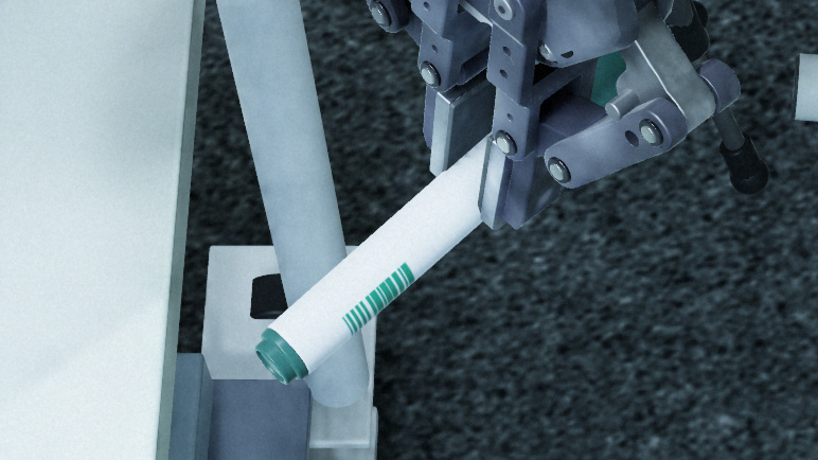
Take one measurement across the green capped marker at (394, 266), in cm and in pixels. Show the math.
Actual size: about 1.7 cm
Opposite edges: (368, 238), (410, 284)
Apparent size = sqrt((410 - 368)^2 + (284 - 238)^2) = 62 px
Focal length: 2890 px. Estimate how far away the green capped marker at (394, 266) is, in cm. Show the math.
Depth = focal length * actual size / apparent size = 2890 * 1.7 / 62 = 79.2 cm
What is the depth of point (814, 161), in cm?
174.5
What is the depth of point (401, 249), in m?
0.767
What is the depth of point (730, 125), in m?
1.693
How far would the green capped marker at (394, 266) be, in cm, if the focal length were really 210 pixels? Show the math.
Depth = focal length * actual size / apparent size = 210 * 1.7 / 62 = 5.8 cm
